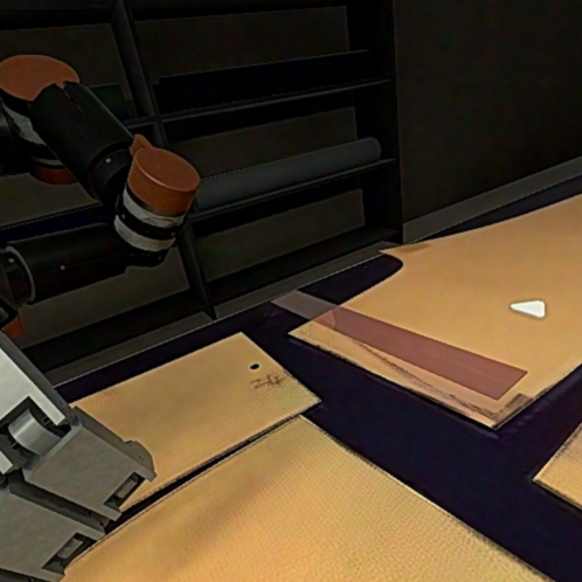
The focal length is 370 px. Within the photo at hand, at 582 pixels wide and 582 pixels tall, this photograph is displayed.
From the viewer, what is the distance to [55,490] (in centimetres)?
14.1

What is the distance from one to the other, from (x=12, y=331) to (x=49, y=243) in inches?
4.39

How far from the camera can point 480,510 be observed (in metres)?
0.263

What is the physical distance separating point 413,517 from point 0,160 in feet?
2.373

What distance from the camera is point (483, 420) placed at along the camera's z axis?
12.83 inches

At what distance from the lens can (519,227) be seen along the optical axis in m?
0.755

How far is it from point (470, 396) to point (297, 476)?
6.99 inches

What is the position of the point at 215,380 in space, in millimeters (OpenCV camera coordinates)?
(-94, 110, 440)

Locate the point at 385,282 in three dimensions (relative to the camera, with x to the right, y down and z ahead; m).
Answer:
(0.152, -0.013, 0.622)

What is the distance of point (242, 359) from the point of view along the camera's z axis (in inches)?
18.65

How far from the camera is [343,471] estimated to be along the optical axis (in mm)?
301

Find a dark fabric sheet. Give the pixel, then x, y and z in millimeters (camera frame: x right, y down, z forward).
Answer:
(437, 464), at (115, 139, 300)

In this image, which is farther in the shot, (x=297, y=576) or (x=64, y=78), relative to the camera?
(x=64, y=78)

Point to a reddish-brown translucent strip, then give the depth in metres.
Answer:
[477, 378], 0.369 metres

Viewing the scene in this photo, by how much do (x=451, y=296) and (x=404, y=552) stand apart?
0.374 m

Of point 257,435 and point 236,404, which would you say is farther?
point 236,404

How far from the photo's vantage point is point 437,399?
358 millimetres

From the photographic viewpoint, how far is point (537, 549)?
23.7cm
